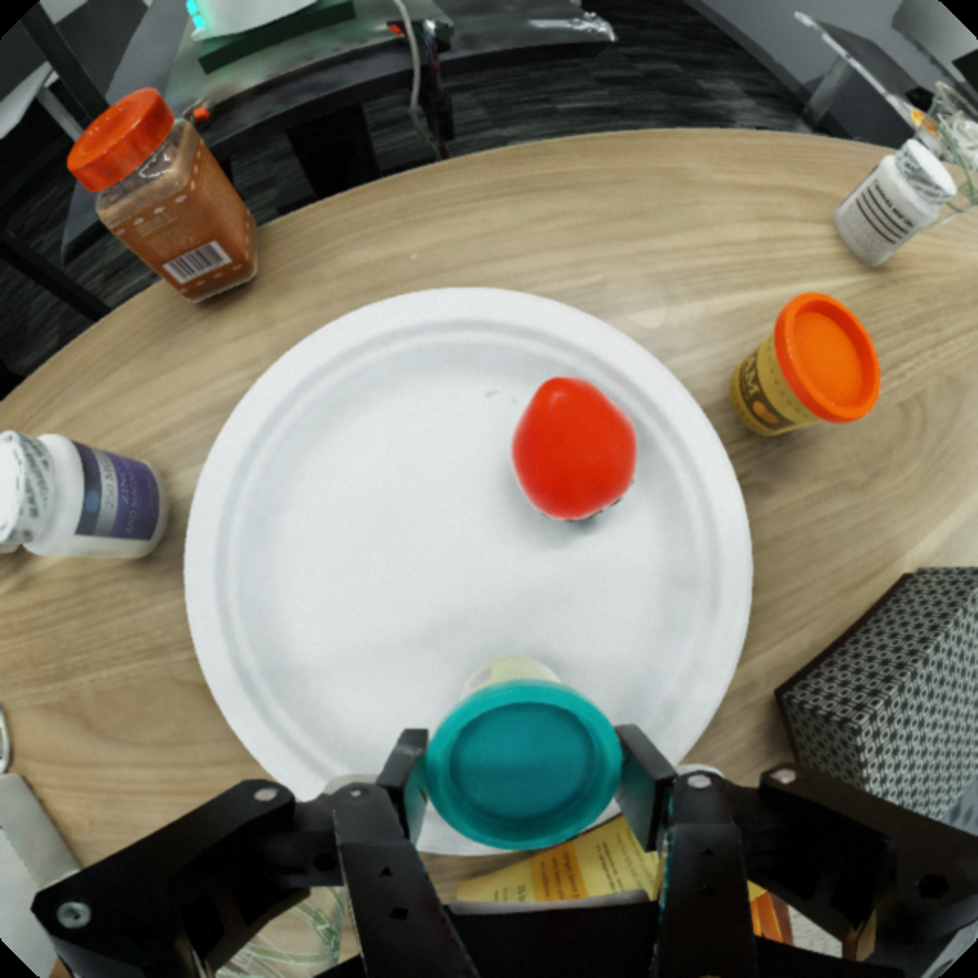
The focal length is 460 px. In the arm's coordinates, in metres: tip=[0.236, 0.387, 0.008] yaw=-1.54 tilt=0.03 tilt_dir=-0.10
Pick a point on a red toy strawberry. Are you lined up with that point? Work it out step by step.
Red toy strawberry: at (576, 469)
Going straight down, the gripper lands at: (513, 716)
Offset right in the picture ≈ 0.018 m
Offset up in the picture ≈ 0.084 m
Picture right, in the arm's axes = (cos(yaw), sin(yaw)) = (cos(-1.54), sin(-1.54)) = (0.031, -1.000)
Picture up, in the arm's axes = (-sin(yaw), cos(yaw)) = (1.000, 0.031)
Move = offset right * picture right + offset up * picture up = 0.018 * (0.031, -1.000) + 0.084 * (1.000, 0.031) = (0.085, -0.015) m
Target = tip + move = (0.236, 0.387) + (0.085, -0.015) = (0.321, 0.372) m
Distance to move = sqrt(0.085^2 + (-0.015)^2) = 0.086 m
Lined up (within 0.02 m)? 0.086 >= 0.02, so no
